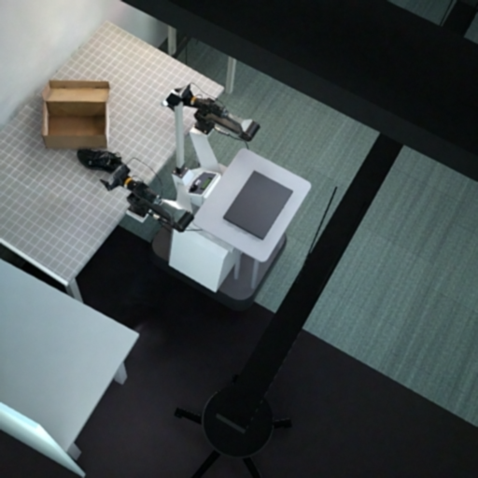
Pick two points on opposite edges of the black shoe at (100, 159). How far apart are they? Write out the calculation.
Physical size ≈ 10.6 cm
Opposite edges: (99, 170), (101, 150)
Size in pixels = sqrt((101 - 99)^2 + (170 - 150)^2) = 20 px
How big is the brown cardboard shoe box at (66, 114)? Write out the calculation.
Physical size ≈ 33.6 cm
Opposite edges: (42, 114), (109, 114)
Size in pixels = 109 - 42 = 67 px
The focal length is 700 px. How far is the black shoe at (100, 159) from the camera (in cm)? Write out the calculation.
Depth = focal length * physical size / size in pixels = 700 * 10.6 / 20 = 371.0 cm
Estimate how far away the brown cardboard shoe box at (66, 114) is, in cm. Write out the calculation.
Depth = focal length * physical size / size in pixels = 700 * 33.6 / 67 = 351.0 cm
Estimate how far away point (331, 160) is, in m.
4.639
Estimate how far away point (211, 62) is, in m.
4.902
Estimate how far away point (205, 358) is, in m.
4.000
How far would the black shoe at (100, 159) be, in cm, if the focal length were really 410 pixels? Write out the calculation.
Depth = focal length * physical size / size in pixels = 410 * 10.6 / 20 = 217.3 cm
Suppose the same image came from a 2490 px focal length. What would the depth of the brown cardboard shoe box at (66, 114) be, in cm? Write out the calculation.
Depth = focal length * physical size / size in pixels = 2490 * 33.6 / 67 = 1248.7 cm
